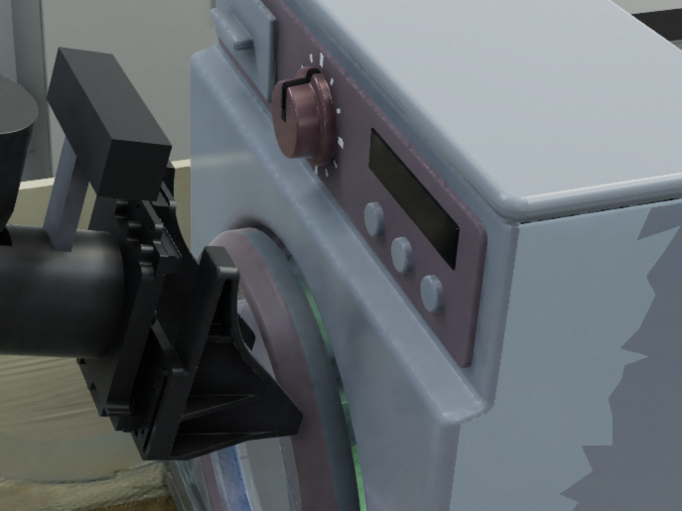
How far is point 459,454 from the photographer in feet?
1.872

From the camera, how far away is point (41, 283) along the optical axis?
571mm

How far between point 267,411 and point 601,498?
15.3 cm

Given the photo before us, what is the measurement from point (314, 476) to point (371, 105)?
0.611 feet

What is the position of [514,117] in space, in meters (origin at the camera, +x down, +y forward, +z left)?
(-0.057, 0.572, -0.071)

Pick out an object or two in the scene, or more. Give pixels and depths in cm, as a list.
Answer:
- laundry machine dial [312,106]: 66.4 cm
- laundry machine soap drawer [248,29]: 76.0 cm

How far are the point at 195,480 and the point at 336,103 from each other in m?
0.446

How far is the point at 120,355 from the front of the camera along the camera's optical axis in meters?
0.588

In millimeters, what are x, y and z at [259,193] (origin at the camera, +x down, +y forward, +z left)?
(-34, 752, 44)

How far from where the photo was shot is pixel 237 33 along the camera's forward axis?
75.8 centimetres

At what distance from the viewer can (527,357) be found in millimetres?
555

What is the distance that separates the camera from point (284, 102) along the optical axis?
0.673 metres

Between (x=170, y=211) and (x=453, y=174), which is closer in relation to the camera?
(x=453, y=174)

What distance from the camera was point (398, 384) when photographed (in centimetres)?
59.9

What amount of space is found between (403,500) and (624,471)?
9.7 cm

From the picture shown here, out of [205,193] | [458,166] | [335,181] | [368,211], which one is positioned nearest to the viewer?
[458,166]

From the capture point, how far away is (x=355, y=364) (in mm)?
646

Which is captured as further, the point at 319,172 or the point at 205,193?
the point at 205,193
